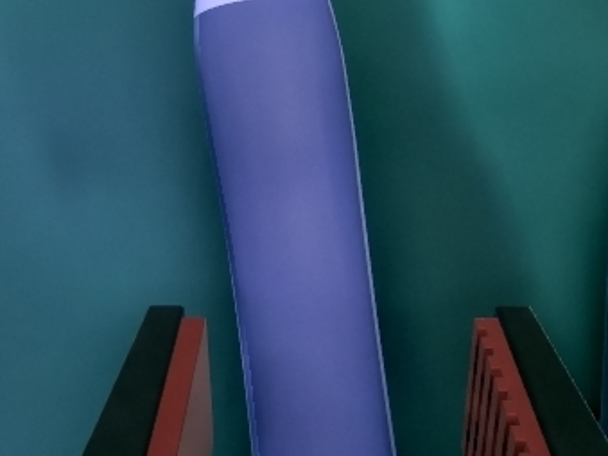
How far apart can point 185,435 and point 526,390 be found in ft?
0.13

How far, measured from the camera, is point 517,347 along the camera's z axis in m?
0.10

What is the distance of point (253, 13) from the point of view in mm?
119

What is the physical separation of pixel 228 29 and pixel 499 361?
61 mm

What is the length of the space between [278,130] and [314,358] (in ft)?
0.11

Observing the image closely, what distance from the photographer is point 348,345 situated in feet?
0.39

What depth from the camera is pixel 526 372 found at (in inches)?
3.66

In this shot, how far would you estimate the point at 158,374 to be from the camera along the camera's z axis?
9.3 cm

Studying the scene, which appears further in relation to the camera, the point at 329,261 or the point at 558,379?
the point at 329,261

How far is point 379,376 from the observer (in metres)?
0.12

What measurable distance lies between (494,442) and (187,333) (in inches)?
1.55

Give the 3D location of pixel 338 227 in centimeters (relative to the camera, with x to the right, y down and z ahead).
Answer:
(0.5, 0.0, 12.2)

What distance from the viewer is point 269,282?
4.77 inches

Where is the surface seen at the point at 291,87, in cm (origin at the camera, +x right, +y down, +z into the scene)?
(-0.2, -2.1, 11.9)

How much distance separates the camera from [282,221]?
121 mm

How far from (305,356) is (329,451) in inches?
0.54

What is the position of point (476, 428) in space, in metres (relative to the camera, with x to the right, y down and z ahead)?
(0.022, 0.026, 0.105)

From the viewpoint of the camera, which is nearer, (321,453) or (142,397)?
(142,397)

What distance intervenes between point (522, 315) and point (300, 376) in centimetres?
3.3

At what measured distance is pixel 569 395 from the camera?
0.293 ft

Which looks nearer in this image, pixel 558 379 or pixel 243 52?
pixel 558 379
